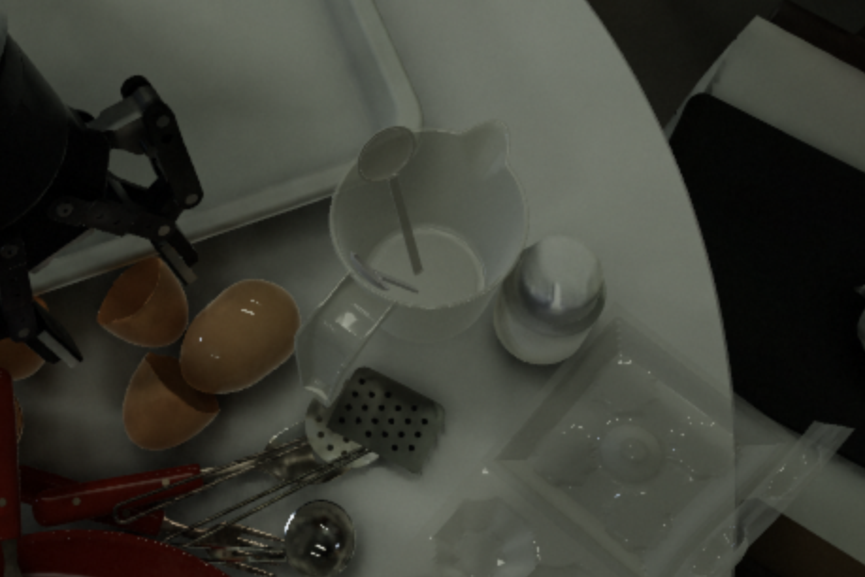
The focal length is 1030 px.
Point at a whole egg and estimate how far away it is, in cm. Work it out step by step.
Location: (232, 319)
Endpoints: (189, 384), (288, 294)
Size in pixels = sqrt((288 - 189)**2 + (384 - 294)**2) = 134 px
Physical size ~ 6.3 cm
Distance = focal length * physical size / size in pixels = 1030 * 6.3 / 134 = 48.4 cm
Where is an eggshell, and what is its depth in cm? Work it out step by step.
Location: (164, 402)
Endpoints: (132, 378), (192, 435)
Size in pixels = sqrt((192 - 132)**2 + (435 - 378)**2) = 83 px
Physical size ~ 3.8 cm
Distance = focal length * physical size / size in pixels = 1030 * 3.8 / 83 = 47.2 cm
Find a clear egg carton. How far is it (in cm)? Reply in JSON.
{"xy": [603, 510], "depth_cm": 45.9}
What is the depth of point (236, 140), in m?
0.548
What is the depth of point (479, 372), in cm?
49.9
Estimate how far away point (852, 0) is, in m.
1.369
